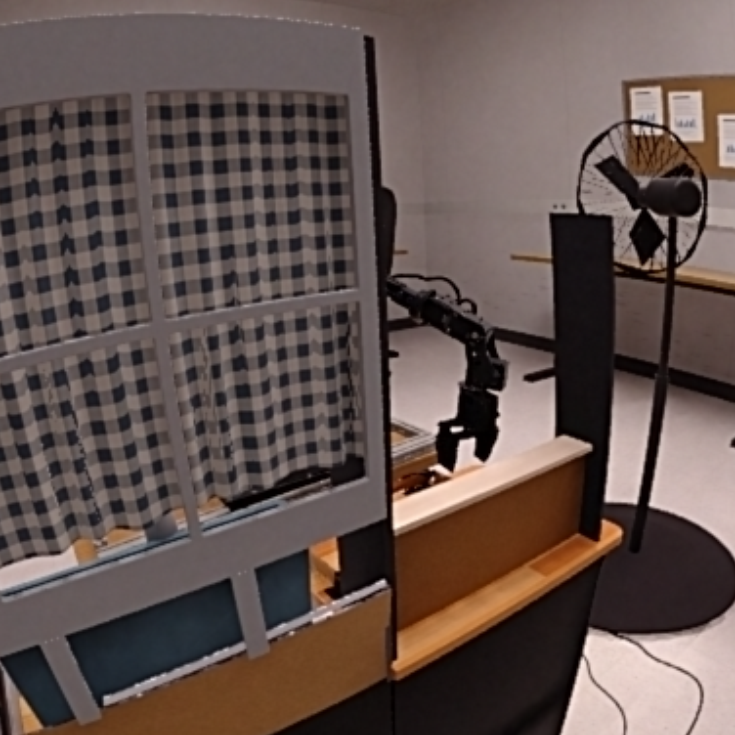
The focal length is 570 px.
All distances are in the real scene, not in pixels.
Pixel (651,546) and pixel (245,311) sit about 59.4 inches from each other.
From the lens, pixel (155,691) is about 13.3 inches away.
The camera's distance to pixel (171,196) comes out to 12.3 inches.
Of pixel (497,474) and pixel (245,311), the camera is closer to pixel (245,311).
